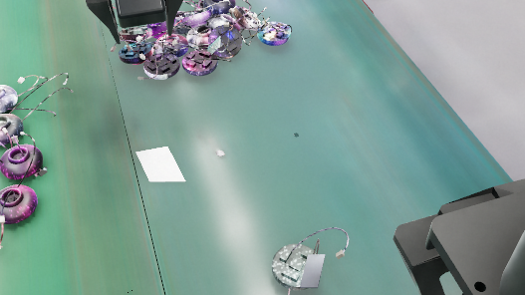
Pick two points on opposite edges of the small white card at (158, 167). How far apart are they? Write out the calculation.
Real size ~ 3.1 cm
Opposite edges: (146, 173), (174, 160)
Size in the image = sqrt((174 - 146)**2 + (173 - 160)**2) = 31 px
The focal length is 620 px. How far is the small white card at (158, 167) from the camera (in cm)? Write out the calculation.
Depth = focal length * real size / size in the image = 620 * 3.1 / 31 = 62.0 cm
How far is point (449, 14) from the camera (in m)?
2.140
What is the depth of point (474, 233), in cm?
23.3
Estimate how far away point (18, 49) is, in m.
0.776
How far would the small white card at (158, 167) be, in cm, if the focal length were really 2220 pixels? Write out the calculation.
Depth = focal length * real size / size in the image = 2220 * 3.1 / 31 = 222.0 cm
